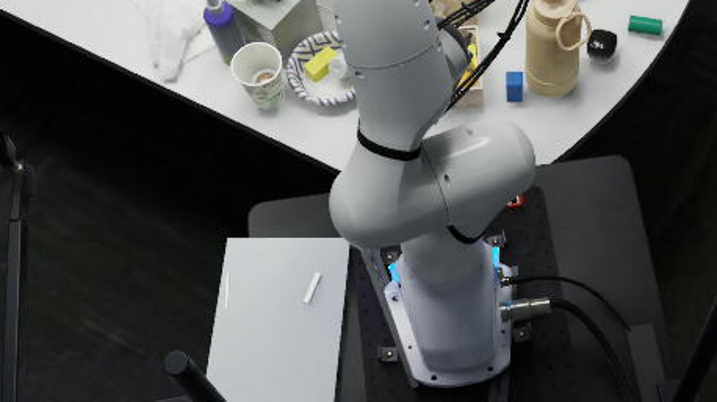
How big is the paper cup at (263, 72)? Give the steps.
True size ≈ 11.7 cm
Endpoints: (243, 46), (283, 98)
Size in pixels = √((283 − 243)² + (98 − 46)²) = 66 px
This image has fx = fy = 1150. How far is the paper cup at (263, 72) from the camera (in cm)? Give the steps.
Depth = focal length × true size ÷ size in pixels = 1150 × 11.7 ÷ 66 = 203.9 cm
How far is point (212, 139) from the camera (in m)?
2.866
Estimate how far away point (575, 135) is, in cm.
200.5
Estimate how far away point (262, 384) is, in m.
1.654
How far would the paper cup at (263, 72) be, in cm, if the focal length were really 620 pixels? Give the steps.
Depth = focal length × true size ÷ size in pixels = 620 × 11.7 ÷ 66 = 109.9 cm
